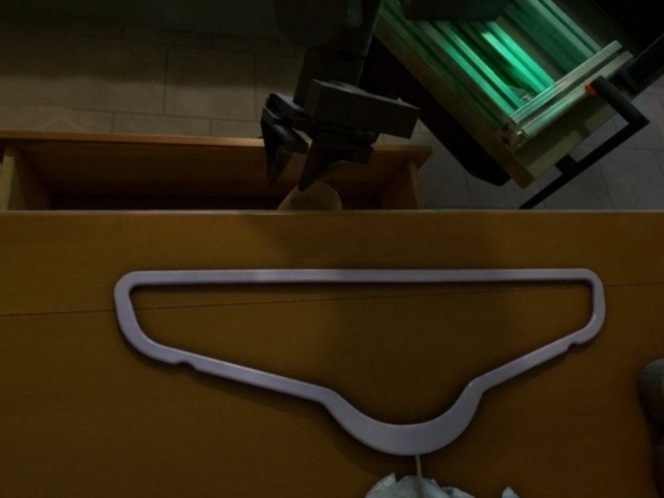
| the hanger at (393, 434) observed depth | 12.9 in |
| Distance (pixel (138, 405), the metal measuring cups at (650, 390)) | 16.6 in |
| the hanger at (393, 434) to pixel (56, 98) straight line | 57.5 in |
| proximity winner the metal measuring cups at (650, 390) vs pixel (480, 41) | The metal measuring cups at (650, 390) |
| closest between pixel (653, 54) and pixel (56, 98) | Pixel (653, 54) |
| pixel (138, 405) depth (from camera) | 12.2 in |
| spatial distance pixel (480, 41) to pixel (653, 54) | 10.5 in |
